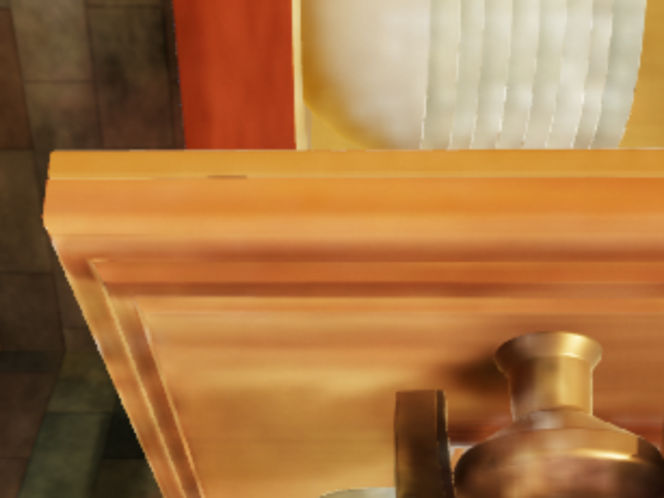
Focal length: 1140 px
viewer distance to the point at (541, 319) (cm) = 15.9
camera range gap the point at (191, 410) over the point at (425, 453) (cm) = 4.6
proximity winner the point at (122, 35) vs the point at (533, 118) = point at (533, 118)
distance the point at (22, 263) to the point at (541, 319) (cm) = 74.4
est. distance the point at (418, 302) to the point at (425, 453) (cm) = 2.3
